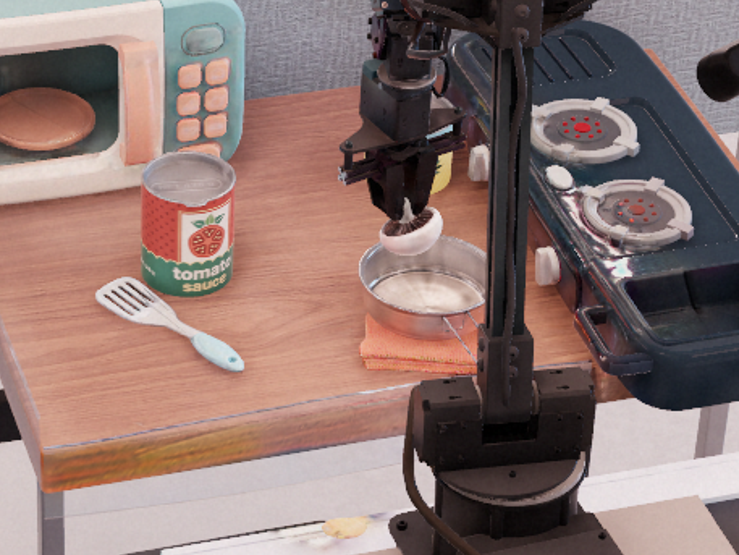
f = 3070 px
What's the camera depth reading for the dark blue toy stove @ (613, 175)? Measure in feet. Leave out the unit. 7.3
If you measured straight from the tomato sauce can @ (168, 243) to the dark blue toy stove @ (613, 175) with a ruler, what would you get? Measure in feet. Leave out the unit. 1.1
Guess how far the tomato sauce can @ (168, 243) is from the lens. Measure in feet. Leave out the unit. 7.0
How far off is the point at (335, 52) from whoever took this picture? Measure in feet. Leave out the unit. 7.8
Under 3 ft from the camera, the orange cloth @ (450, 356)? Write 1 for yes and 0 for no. 0
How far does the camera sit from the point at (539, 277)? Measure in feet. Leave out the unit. 7.1
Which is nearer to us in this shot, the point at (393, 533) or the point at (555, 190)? point at (393, 533)
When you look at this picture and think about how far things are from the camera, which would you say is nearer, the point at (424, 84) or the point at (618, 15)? point at (424, 84)
